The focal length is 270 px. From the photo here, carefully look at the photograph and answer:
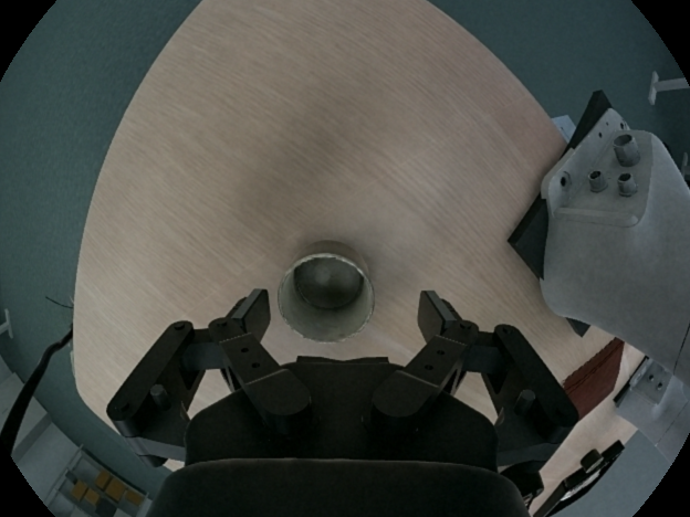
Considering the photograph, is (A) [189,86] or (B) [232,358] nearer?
(B) [232,358]

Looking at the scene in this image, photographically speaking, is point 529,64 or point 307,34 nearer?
point 307,34

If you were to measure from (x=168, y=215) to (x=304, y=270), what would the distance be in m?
0.12

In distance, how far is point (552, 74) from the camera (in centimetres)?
89.3

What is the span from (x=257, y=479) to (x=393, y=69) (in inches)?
8.30

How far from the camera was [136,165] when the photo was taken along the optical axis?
163 millimetres

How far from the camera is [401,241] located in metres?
0.19

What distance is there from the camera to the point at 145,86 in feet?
0.48

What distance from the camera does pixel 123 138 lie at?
0.16m

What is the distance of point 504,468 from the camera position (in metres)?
0.30

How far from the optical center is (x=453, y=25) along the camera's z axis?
14.1 cm

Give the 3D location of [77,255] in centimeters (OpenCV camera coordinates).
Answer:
(-170.6, -2.0, 109.3)

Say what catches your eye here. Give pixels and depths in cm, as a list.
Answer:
- cup (335,280): 18.7 cm

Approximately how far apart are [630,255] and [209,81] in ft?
1.02

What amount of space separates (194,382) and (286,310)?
2.97 inches

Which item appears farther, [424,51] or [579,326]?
[579,326]

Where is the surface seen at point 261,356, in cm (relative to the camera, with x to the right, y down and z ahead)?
(-2.5, 3.0, 7.4)

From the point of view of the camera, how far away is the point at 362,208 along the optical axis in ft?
0.59
